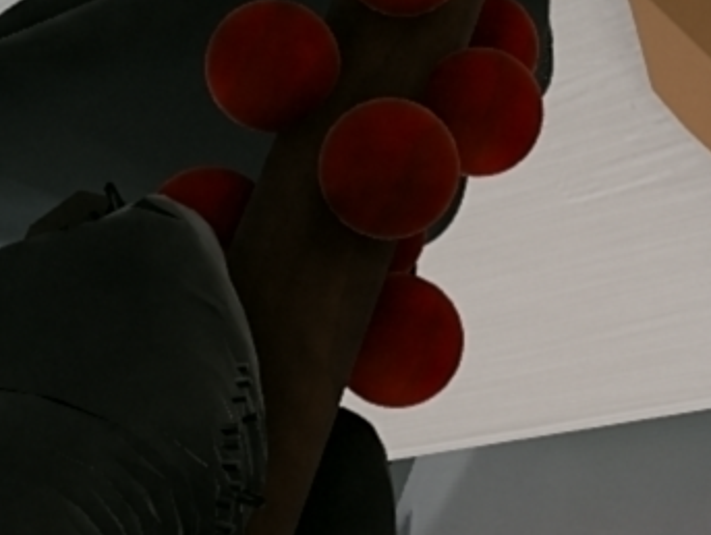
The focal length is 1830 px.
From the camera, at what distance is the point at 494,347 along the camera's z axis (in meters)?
0.930

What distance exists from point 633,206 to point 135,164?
0.451 meters

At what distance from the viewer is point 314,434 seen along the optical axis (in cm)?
11.2

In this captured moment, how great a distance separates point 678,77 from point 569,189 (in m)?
0.145

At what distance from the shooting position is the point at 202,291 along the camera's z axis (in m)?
0.094

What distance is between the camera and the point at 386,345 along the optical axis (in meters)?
0.117

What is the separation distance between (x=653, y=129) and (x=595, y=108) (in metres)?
0.025

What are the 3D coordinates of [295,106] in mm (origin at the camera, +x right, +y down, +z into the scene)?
(-4, -10, 120)

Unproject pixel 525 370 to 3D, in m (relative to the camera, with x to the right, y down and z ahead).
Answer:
(0.087, 0.053, 0.940)

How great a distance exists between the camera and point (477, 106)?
121 millimetres

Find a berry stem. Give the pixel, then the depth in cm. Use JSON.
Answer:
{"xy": [363, 202], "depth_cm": 11.3}

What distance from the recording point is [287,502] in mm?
110

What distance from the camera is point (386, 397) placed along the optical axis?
0.119m

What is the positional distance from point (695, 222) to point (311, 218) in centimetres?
67.3

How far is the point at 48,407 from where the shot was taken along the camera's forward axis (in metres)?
0.080
